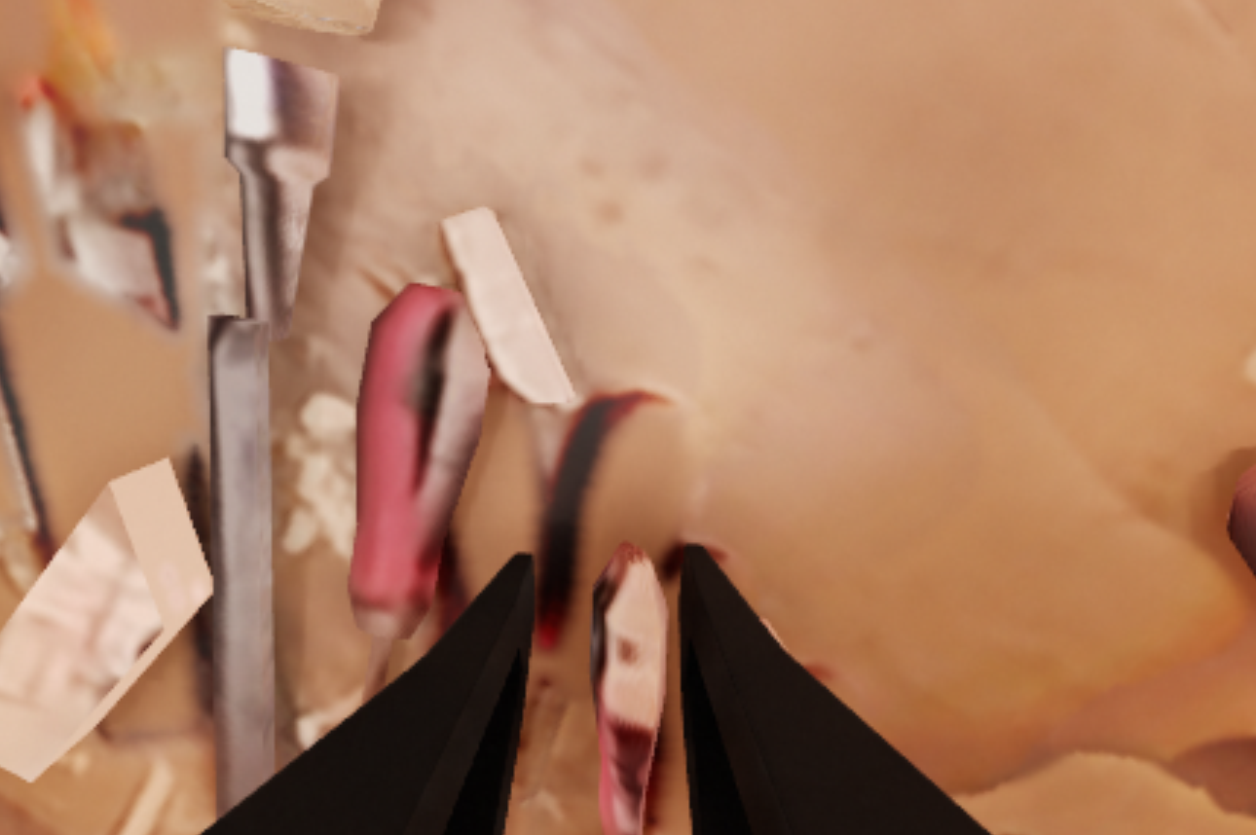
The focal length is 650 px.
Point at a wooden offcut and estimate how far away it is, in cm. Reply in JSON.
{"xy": [86, 620], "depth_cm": 10.4}
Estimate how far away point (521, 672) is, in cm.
9.9
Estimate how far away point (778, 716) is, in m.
0.061
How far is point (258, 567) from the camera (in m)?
0.106
